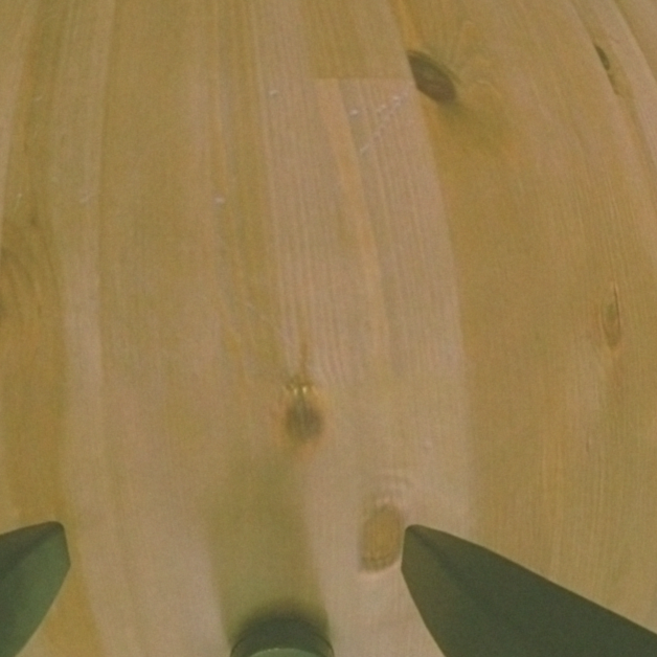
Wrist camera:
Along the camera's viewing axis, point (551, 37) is 19cm out.
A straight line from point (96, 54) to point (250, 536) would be 22cm long.
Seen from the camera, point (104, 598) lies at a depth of 14cm.
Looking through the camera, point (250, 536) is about 15cm away.
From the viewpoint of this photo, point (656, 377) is 19cm away.
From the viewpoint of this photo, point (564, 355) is 18cm away.
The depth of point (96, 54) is 15cm.
